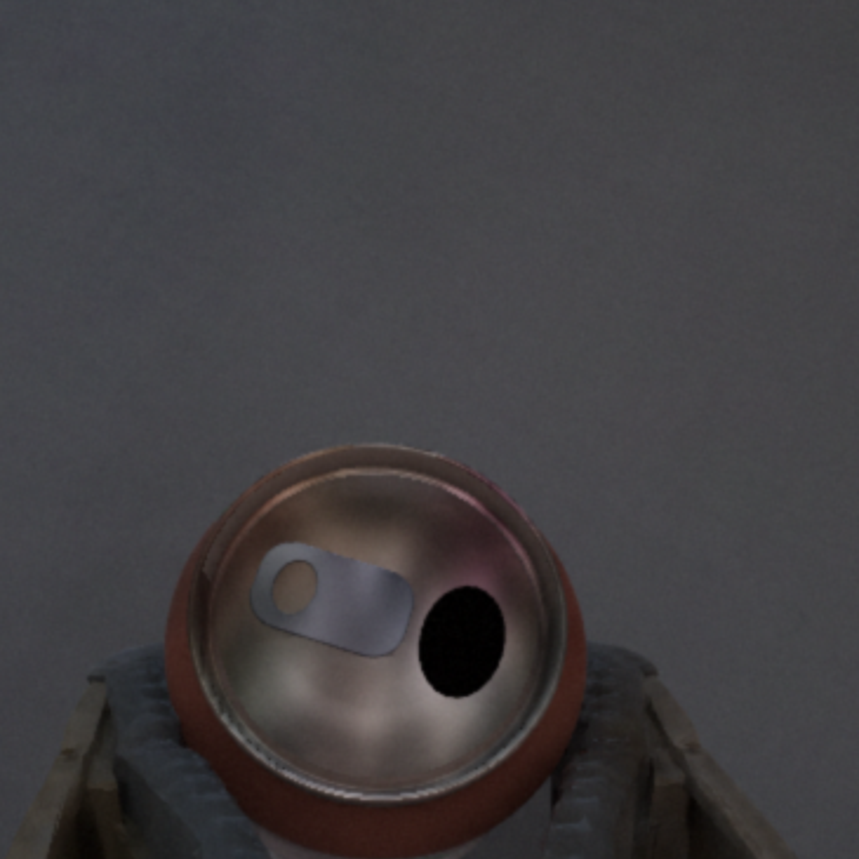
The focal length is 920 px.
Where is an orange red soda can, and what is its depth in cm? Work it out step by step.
Pixel: (342, 688)
Endpoints: (247, 488), (505, 819)
Size in pixels = √((505 - 247)² + (819 - 488)²) = 420 px
Actual size ≈ 6.3 cm
Depth = focal length × actual size / size in pixels = 920 × 6.3 / 420 = 13.8 cm
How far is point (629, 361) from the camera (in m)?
0.33
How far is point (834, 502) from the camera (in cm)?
30.3
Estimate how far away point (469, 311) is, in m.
0.33
